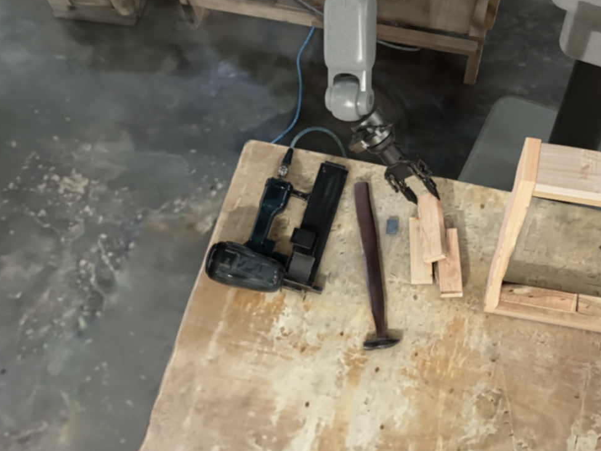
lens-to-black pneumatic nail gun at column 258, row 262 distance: 1.69 meters
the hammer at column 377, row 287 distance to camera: 1.69 meters
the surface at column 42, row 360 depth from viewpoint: 2.58 meters
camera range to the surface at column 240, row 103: 2.88 meters
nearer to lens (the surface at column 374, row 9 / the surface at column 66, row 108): The surface at column 374, row 9
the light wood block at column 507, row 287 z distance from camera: 1.62 meters
